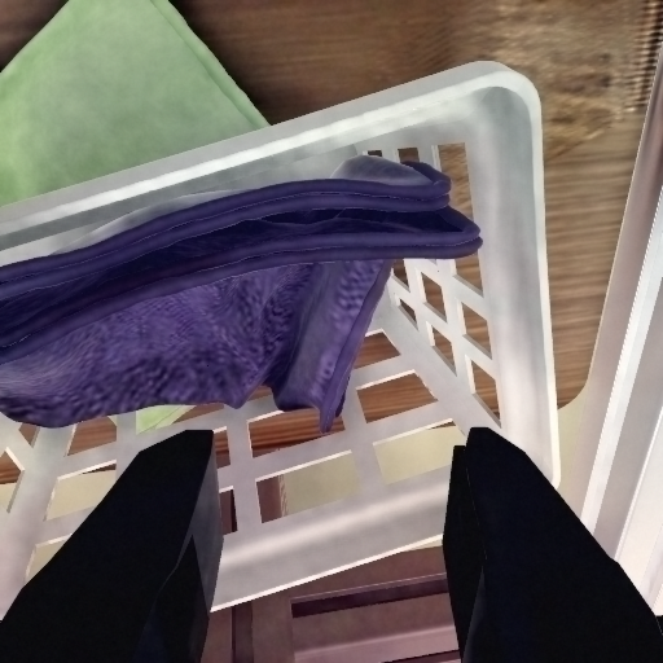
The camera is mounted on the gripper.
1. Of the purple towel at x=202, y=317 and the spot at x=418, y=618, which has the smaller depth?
purple towel at x=202, y=317
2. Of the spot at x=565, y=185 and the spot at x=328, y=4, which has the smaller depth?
spot at x=328, y=4
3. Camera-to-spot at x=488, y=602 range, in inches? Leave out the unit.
2.7
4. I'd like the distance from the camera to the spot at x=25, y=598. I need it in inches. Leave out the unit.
2.7
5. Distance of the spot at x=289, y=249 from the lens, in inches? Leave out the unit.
3.5
